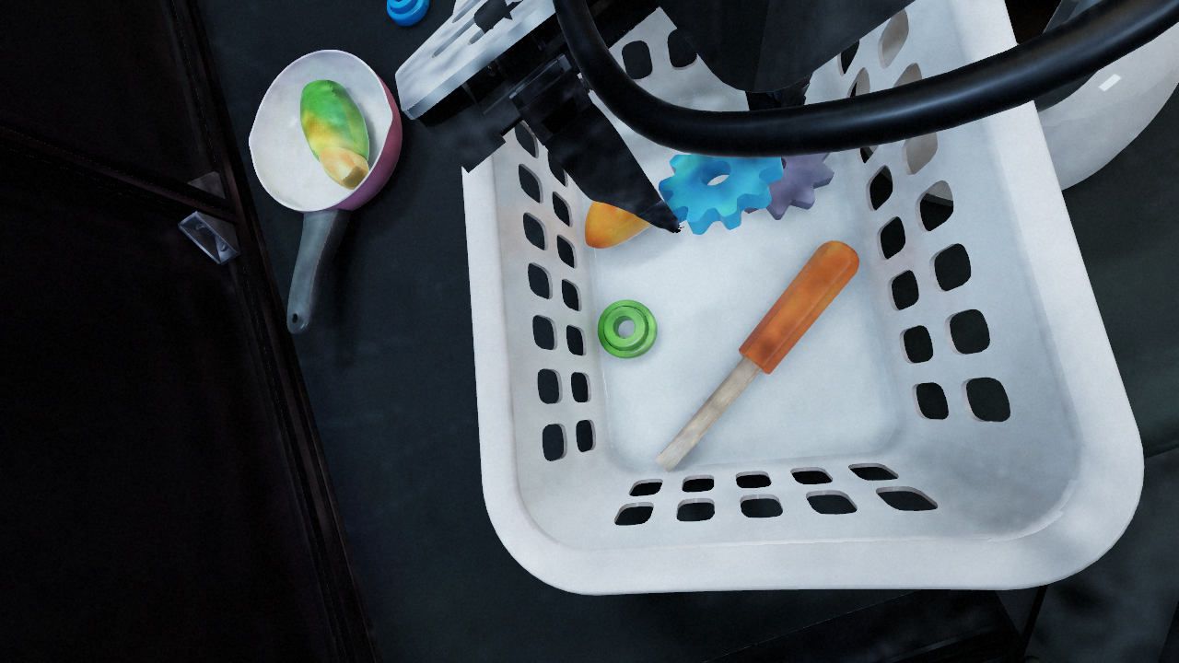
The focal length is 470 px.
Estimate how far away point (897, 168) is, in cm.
20.4
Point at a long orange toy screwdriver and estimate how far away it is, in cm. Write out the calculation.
Pixel: (767, 347)
Edges: (662, 467), (849, 245)
Size in pixels = √((849 - 662)² + (467 - 245)²) = 290 px
True size ≈ 14.8 cm
Depth = focal length × true size / size in pixels = 470 × 14.8 / 290 = 24.0 cm
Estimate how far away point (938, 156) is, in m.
0.176
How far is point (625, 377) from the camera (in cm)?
27.6
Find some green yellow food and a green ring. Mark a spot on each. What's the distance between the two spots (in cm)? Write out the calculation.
Green yellow food: pixel (335, 145), depth ≈ 32.3 cm
Green ring: pixel (635, 311), depth ≈ 26.6 cm
Offset in the image plane ≈ 23.1 cm
Depth offset = 32.3 - 26.6 = 5.7 cm
Total distance = √(offset in the image plane² + depth offset²) = √(23.1² + 5.7²) = 23.8 cm
